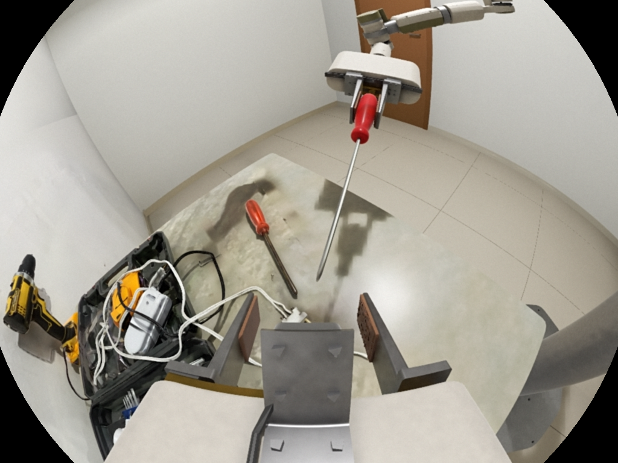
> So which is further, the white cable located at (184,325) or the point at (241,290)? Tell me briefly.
It's the point at (241,290).
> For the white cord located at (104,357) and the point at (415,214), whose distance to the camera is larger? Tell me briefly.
It would be the point at (415,214).
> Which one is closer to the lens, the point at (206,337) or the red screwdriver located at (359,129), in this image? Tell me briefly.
Should be the red screwdriver located at (359,129).
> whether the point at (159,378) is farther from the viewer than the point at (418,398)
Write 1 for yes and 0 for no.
1
